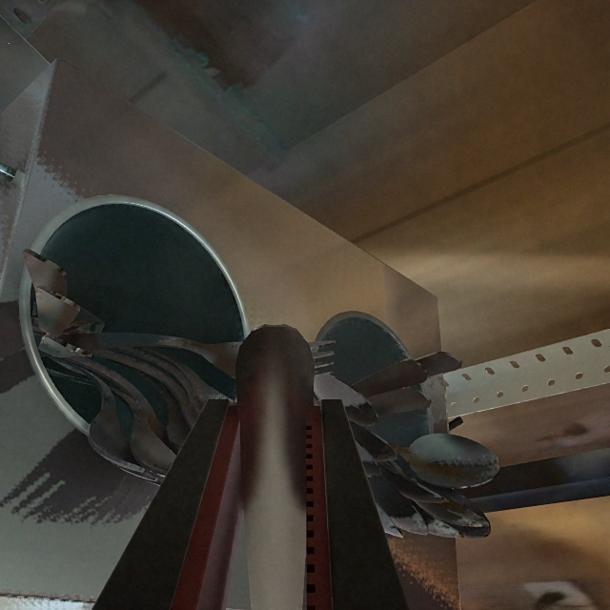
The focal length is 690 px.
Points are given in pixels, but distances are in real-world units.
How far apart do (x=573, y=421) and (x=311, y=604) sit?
0.672 metres

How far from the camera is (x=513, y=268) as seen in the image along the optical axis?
1.852ft

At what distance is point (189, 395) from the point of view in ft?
1.031

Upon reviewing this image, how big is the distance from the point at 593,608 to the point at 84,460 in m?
0.972

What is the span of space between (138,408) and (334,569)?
21.7cm

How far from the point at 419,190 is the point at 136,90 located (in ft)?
0.754

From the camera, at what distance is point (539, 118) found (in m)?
0.462

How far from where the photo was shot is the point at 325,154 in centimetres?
52.8

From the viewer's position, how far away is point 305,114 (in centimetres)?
50.6

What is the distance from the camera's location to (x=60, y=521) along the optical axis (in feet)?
0.816

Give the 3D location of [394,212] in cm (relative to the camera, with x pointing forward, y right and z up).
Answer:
(55.2, 7.1, 7.4)

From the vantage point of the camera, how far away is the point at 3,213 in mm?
284

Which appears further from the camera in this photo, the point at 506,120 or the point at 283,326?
the point at 506,120

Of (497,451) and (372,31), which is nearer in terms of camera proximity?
(372,31)

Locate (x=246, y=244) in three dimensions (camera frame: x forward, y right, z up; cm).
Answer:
(36.9, -3.1, 3.2)

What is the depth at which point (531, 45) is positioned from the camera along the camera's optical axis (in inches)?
16.85
